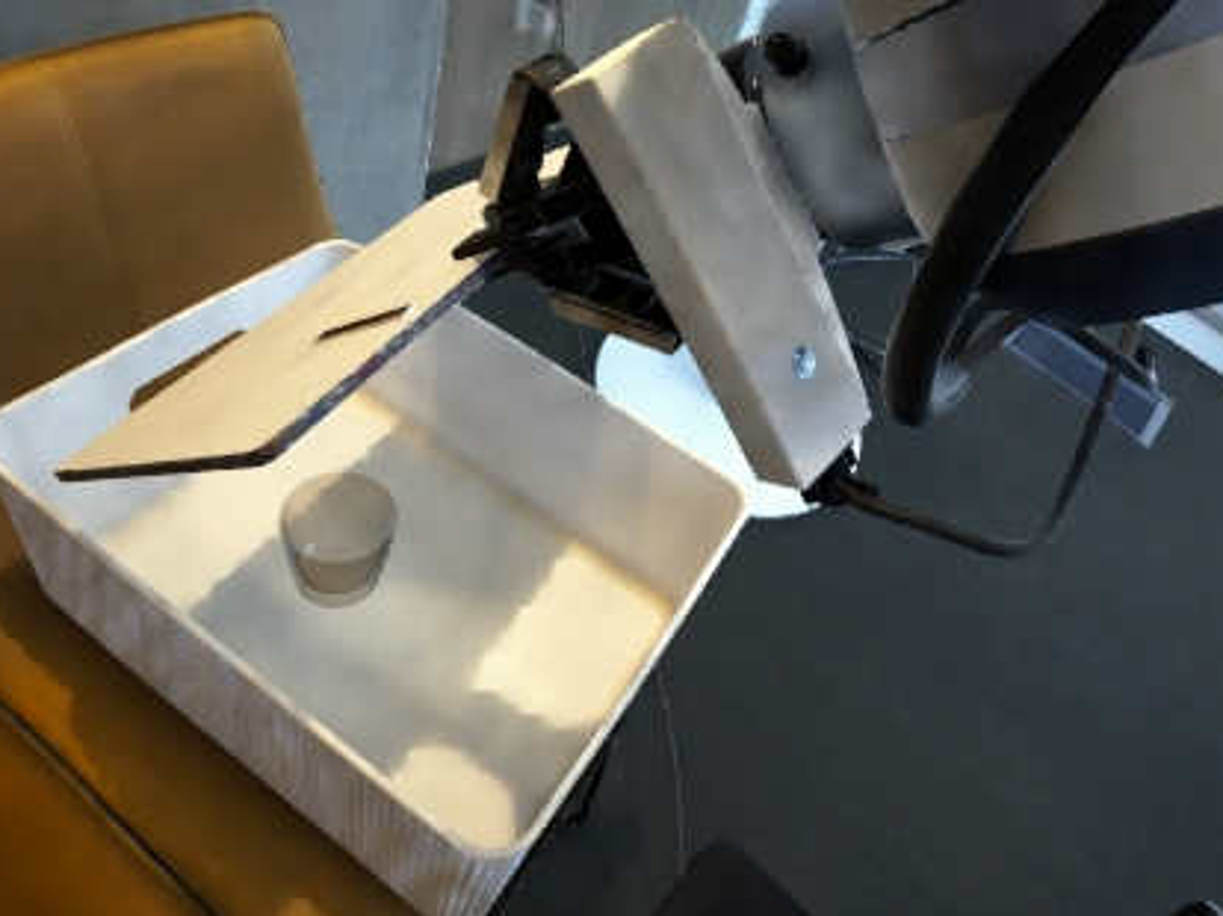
1. Tell me the distance from the camera to the pale beige board located at (228,415).
353mm.
2. Find the depth of the clear tumbler located at (344,527).
657mm.
3. Estimate, in the real 3D scene, the distance from the pale beige board located at (228,415) to the clear tumbler located at (344,527).
325mm.
4. Measure the width of the clear tumbler located at (344,527) from the image.
75mm.
